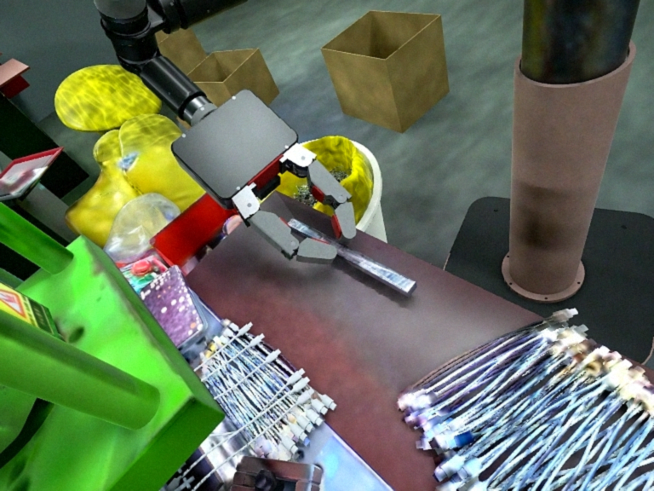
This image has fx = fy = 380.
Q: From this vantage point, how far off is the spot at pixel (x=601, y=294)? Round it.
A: 36 inches
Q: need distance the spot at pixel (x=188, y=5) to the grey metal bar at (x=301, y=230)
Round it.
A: 14 inches
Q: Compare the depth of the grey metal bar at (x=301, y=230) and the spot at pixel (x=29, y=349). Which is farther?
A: The grey metal bar at (x=301, y=230)
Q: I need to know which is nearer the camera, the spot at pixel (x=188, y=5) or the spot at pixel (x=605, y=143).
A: The spot at pixel (x=188, y=5)
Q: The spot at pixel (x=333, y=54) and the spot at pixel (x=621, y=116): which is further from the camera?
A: The spot at pixel (x=333, y=54)
